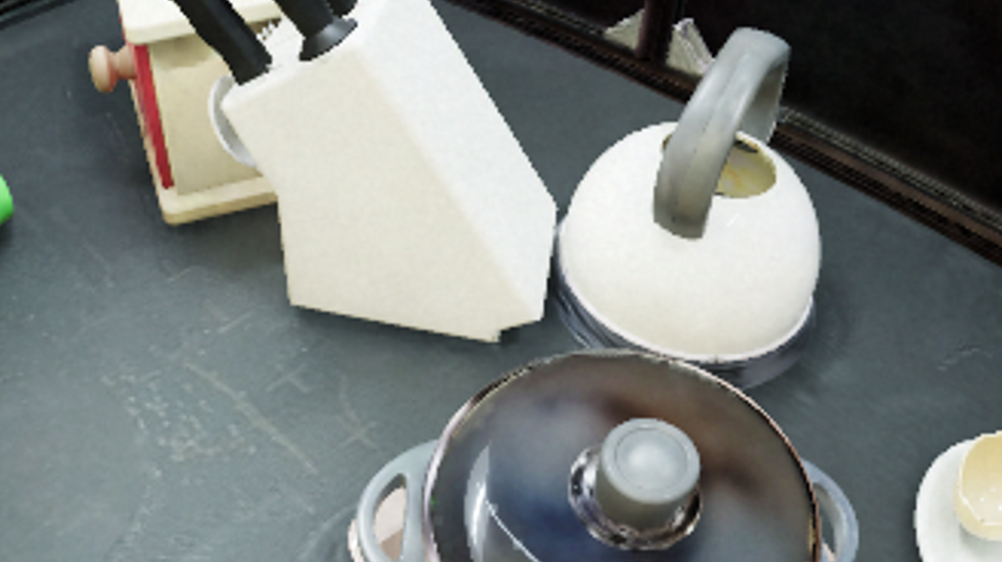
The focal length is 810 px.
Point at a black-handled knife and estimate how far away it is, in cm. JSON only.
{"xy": [242, 47], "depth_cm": 27.6}
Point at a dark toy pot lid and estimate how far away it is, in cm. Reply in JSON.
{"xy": [694, 536], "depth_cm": 19.1}
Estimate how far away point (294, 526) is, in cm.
26.8
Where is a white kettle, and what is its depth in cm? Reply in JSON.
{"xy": [734, 270], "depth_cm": 29.9}
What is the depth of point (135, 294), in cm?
35.3
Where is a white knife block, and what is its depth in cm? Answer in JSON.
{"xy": [438, 206], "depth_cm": 29.3}
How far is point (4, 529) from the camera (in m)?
0.255
